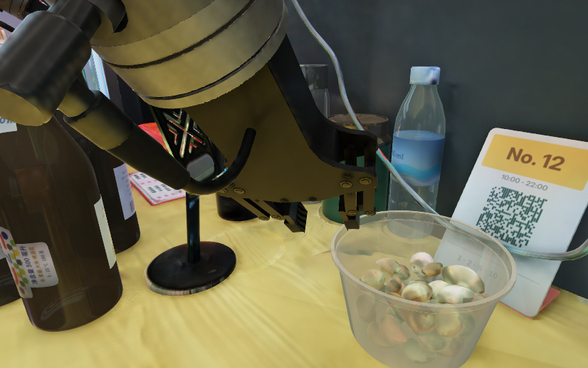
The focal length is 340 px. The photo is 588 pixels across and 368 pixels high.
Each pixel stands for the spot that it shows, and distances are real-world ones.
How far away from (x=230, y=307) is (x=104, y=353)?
0.344 ft

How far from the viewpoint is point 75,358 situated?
0.29 m

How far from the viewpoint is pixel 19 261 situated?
0.935ft

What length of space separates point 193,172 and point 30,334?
0.20 m

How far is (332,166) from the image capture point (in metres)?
0.15

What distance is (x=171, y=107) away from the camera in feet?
0.34

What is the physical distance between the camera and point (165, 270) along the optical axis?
380 millimetres

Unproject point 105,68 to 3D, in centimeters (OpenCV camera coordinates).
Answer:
(-63.2, -39.0, 118.1)

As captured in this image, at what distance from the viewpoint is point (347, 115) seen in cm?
50.1

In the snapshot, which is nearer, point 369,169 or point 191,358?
point 369,169

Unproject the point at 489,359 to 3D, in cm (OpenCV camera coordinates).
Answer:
(15.5, 13.8, 26.0)

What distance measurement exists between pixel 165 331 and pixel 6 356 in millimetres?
121

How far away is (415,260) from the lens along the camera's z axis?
30.7cm

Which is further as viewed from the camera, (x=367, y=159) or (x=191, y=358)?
(x=191, y=358)

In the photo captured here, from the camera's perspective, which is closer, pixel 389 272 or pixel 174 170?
pixel 174 170

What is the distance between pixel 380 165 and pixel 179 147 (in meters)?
0.26

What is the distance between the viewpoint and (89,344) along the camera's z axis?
299mm
